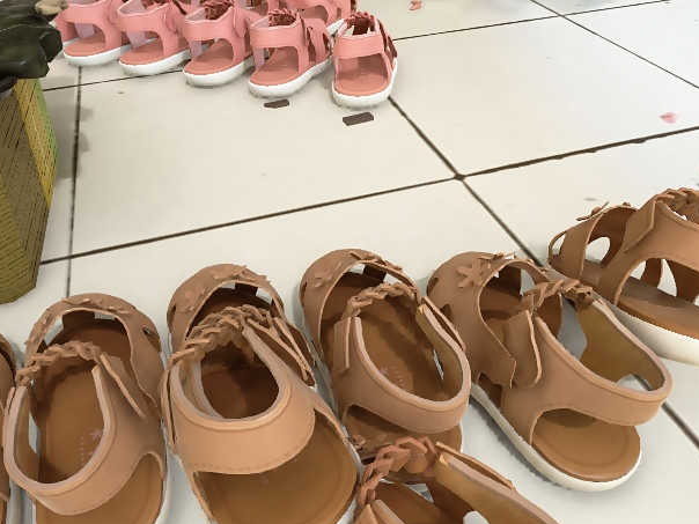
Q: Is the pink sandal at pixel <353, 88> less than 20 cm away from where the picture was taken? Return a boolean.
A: False
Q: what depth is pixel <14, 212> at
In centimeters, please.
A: Approximately 34.8 cm
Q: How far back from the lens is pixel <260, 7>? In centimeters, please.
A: Approximately 73.9 cm
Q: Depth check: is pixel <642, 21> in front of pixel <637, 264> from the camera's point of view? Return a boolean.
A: False
